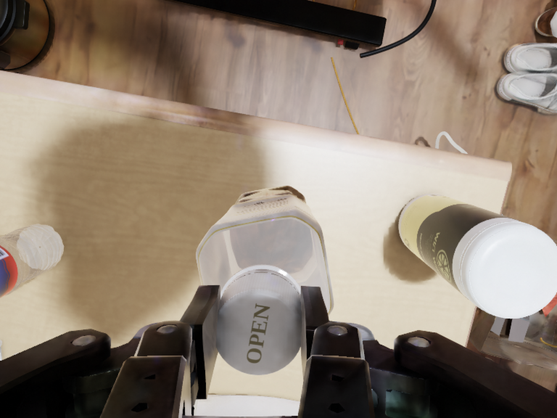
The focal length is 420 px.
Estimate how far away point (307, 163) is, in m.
0.552
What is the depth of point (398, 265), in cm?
57.4
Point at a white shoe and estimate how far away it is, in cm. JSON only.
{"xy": [516, 55], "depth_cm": 120.8}
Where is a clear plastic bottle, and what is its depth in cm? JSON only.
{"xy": [44, 251], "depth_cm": 51.2}
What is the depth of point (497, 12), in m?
1.246
